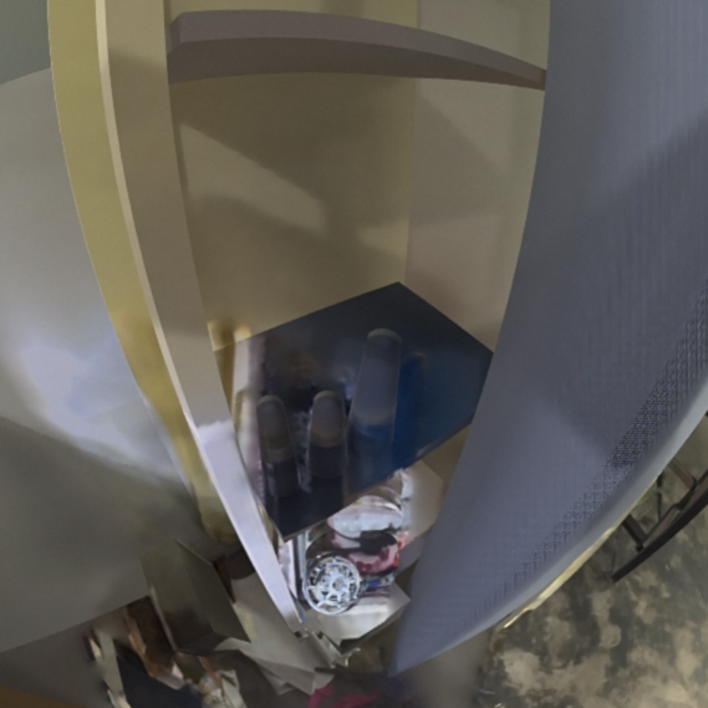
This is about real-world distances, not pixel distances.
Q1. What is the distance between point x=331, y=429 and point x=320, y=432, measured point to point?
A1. 0.014 m.

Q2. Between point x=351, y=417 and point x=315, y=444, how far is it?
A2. 0.069 m.

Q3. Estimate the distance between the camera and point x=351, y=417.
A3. 0.488 m.

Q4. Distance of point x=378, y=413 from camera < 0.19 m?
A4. Nope.

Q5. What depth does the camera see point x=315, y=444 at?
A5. 0.437 m.

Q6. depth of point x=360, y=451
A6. 0.504 m.

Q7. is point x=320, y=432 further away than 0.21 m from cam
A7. Yep.

